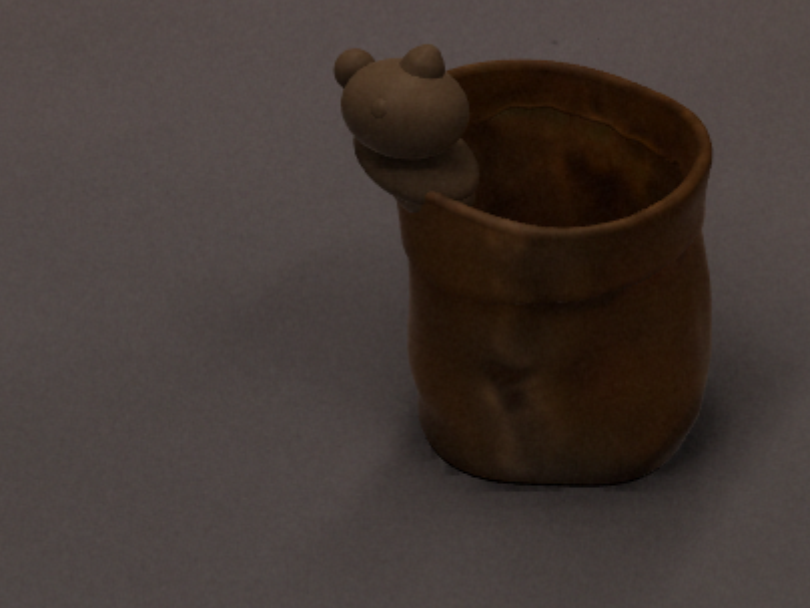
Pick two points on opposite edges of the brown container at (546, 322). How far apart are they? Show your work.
Real size ≈ 10.1 cm
Edge pixels: (522, 60), (522, 485)
Size in the image = 485 - 60 = 425 px
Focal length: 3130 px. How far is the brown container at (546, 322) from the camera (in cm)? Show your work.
Depth = focal length * real size / size in the image = 3130 * 10.1 / 425 = 74.4 cm
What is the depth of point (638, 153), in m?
0.747
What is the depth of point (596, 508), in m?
0.727
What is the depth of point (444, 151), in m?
0.714
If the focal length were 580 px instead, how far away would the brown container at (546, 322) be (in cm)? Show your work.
Depth = focal length * real size / size in the image = 580 * 10.1 / 425 = 13.8 cm
